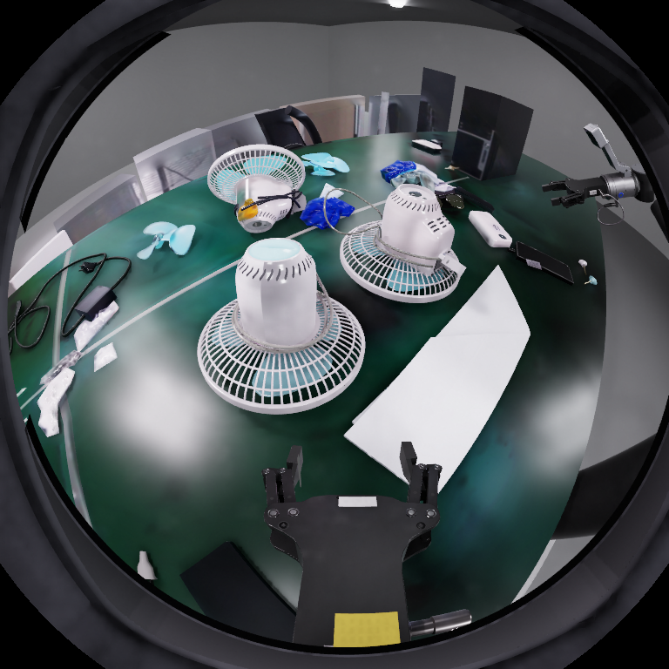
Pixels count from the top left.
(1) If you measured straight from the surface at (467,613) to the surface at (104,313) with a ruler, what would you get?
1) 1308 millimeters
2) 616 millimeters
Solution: 2
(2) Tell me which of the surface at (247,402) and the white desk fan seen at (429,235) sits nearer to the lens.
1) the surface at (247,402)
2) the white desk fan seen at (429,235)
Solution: 1
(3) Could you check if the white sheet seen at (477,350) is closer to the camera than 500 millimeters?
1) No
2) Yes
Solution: 2
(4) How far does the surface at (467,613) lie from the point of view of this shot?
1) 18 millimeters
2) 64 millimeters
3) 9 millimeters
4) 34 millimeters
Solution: 2
